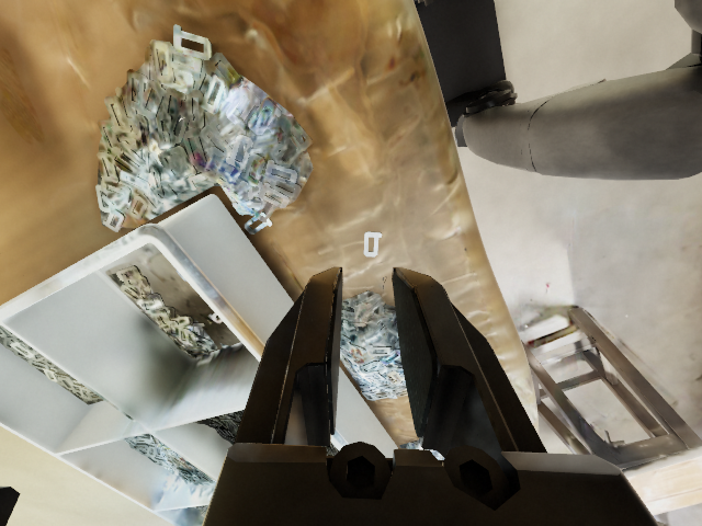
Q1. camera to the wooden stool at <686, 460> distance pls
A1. 813 mm

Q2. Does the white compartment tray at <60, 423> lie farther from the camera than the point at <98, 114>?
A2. Yes

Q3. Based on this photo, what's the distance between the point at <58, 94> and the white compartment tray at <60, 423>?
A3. 175 mm

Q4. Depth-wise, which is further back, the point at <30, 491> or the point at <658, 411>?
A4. The point at <658, 411>

